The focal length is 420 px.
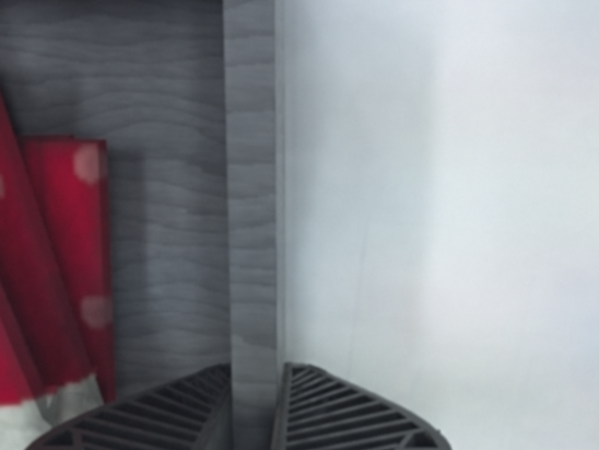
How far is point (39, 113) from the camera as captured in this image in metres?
0.106

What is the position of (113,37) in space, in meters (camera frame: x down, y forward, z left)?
(-0.046, 0.103, 0.046)

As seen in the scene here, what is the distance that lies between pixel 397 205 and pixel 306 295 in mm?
35

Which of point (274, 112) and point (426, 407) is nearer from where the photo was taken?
point (274, 112)

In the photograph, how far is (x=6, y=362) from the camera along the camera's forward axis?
0.284ft

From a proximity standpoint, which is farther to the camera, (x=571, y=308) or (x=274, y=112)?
(x=571, y=308)

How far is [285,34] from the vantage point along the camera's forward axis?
0.109 m

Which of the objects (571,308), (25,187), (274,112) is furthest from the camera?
(571,308)

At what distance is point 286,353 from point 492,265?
0.063 m

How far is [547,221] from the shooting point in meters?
0.114

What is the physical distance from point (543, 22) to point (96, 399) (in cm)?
14.7

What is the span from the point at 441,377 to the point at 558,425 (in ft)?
0.126

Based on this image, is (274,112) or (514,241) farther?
(514,241)

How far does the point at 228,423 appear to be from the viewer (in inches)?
2.85

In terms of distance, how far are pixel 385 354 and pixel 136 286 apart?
0.072m

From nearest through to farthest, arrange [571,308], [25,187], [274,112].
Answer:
[274,112], [25,187], [571,308]

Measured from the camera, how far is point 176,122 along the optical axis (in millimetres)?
106

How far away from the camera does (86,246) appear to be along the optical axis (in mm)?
100

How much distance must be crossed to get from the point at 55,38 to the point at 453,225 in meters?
0.113

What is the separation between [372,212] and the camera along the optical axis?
11.4 cm

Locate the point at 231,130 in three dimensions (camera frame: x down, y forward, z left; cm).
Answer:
(-1.5, 6.8, 1.1)

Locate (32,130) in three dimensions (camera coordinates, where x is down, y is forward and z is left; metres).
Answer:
(-0.024, 0.106, 0.068)

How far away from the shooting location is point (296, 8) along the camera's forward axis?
0.354 feet
